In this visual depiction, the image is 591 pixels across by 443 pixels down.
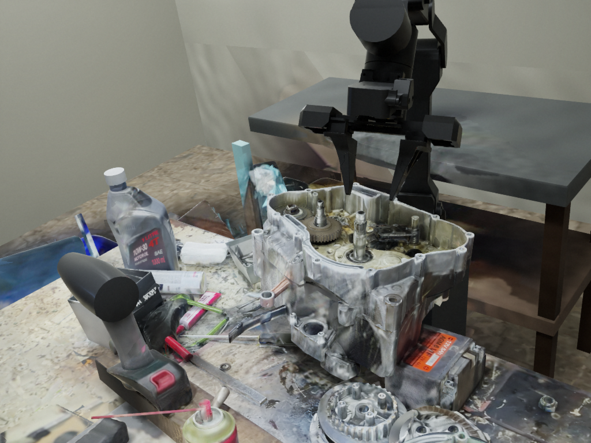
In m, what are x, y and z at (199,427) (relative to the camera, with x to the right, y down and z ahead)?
(-0.089, 0.191, 0.566)

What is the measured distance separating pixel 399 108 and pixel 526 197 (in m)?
0.94

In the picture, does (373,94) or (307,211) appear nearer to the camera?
(373,94)

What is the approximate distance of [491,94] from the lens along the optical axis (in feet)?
6.54

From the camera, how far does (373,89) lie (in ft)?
2.11

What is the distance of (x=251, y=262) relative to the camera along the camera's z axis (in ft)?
3.83

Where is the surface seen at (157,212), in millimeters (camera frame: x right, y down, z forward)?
(-248, -16, 1098)

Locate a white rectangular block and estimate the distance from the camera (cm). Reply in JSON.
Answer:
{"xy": [198, 255], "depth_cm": 118.5}

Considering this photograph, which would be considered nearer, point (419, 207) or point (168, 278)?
point (419, 207)

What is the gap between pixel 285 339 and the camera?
36.63 inches

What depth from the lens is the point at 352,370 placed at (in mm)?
796

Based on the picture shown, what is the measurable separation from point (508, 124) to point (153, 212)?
1.13 metres

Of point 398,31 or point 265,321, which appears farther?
point 265,321

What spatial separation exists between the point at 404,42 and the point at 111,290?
0.43 metres

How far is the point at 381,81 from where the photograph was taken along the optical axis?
695 mm

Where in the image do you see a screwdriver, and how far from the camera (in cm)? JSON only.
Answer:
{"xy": [263, 337], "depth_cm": 93.9}

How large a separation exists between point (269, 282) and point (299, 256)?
0.10 meters

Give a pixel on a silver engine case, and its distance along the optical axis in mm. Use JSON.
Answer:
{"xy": [370, 315], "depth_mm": 747}

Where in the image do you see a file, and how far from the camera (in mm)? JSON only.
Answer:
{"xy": [228, 379], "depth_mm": 874}

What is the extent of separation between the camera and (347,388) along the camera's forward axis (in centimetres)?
78.8

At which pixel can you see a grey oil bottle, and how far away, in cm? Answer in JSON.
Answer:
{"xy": [141, 213], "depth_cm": 108.5}

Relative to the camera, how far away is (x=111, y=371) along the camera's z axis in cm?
76.9
